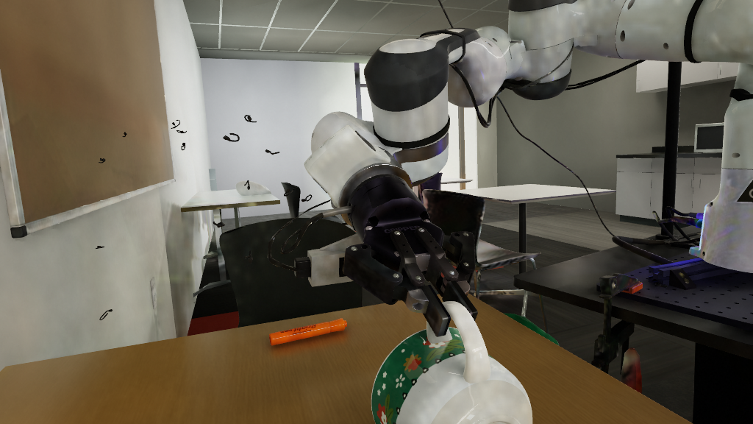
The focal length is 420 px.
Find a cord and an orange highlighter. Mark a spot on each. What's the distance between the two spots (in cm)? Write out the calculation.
Cord: pixel (620, 241), depth ~ 87.9 cm
Orange highlighter: pixel (309, 332), depth ~ 66.0 cm
Offset across the image ~ 62.3 cm
Depth offset = 87.9 - 66.0 = 21.9 cm
Total distance = sqrt(offset across the image**2 + depth offset**2) = sqrt(62.3**2 + 21.9**2) = 66.0 cm
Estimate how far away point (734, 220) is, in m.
0.599
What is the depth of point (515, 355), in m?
0.582
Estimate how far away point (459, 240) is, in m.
0.407
